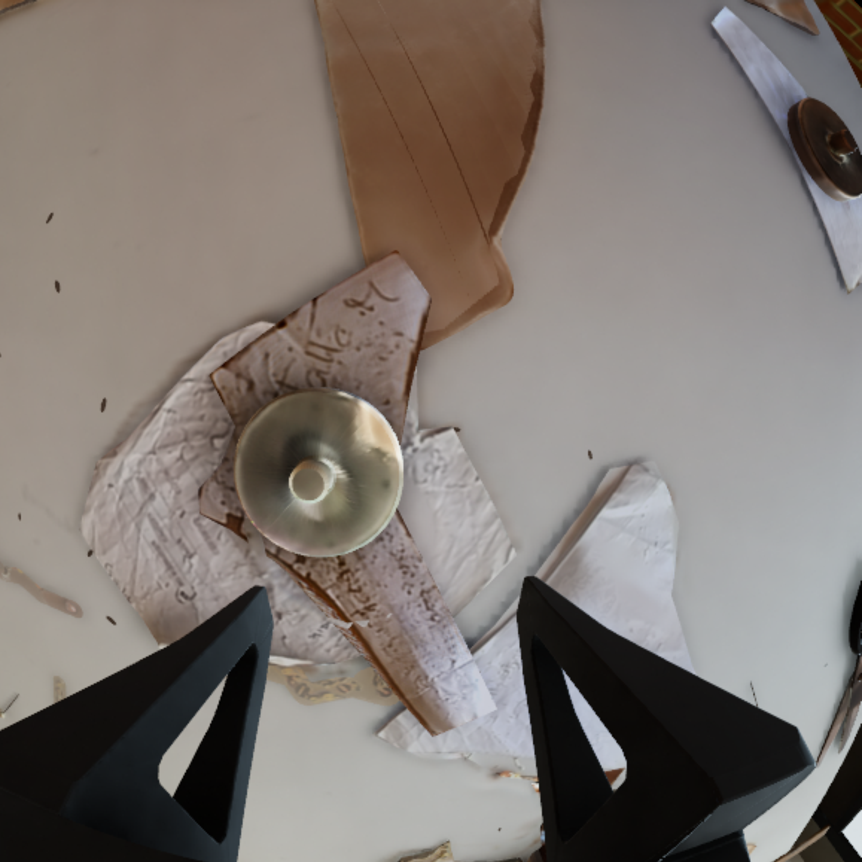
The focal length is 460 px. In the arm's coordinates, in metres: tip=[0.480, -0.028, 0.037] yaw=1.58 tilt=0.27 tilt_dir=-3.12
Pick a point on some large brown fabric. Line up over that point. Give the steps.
Large brown fabric: at (410, 127)
Going straight down, the gripper lands at: (397, 508)
Offset right in the image ≈ 0.008 m
Offset up in the image ≈ 0.168 m
Image right, in the arm's axes = (cos(yaw), sin(yaw)) = (cos(1.58), sin(1.58)) = (-0.009, 1.000)
Image up, in the arm's axes = (-sin(yaw), cos(yaw)) = (-1.000, -0.009)
Move = offset right × image right + offset up × image up = 0.008 × (-0.009, 1.000) + 0.168 × (-1.000, -0.009) = (-0.168, 0.006) m
Goal = tip + move = (0.480, -0.028) + (-0.168, 0.006) = (0.312, -0.022) m
Distance to move = √((-0.168)² + 0.006²) = 0.168 m
Lined up before moving (within 0.02 m)? 0.168 ≥ 0.02, so no
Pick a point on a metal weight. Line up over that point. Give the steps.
Metal weight: at (326, 505)
Going straight down, the gripper lands at: (397, 508)
Offset right in the image ≈ -0.028 m
Offset up in the image ≈ 0.005 m
Image right, in the arm's axes = (cos(yaw), sin(yaw)) = (cos(1.58), sin(1.58)) = (-0.009, 1.000)
Image up, in the arm's axes = (-sin(yaw), cos(yaw)) = (-1.000, -0.009)
Move = offset right × image right + offset up × image up = -0.028 × (-0.009, 1.000) + 0.005 × (-1.000, -0.009) = (-0.005, -0.028) m
Goal = tip + move = (0.480, -0.028) + (-0.005, -0.028) = (0.475, -0.056) m
Distance to move = √((-0.005)² + (-0.028)²) = 0.028 m
Lined up before moving (within 0.02 m)? 0.028 ≥ 0.02, so no
